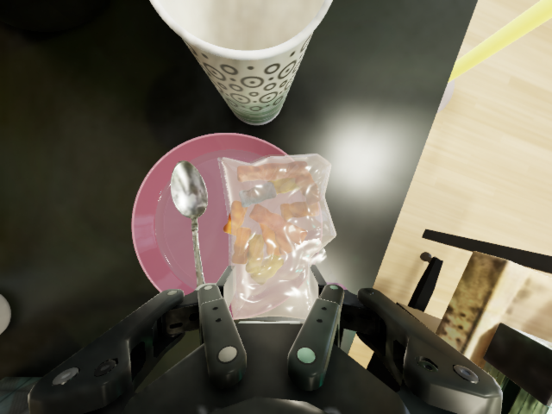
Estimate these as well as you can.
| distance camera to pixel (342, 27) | 19.1 cm |
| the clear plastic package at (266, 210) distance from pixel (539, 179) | 171.1 cm |
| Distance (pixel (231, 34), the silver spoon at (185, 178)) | 13.2 cm |
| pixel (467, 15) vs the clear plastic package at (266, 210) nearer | the clear plastic package at (266, 210) |
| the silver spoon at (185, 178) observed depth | 18.4 cm |
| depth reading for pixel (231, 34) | 14.8 cm |
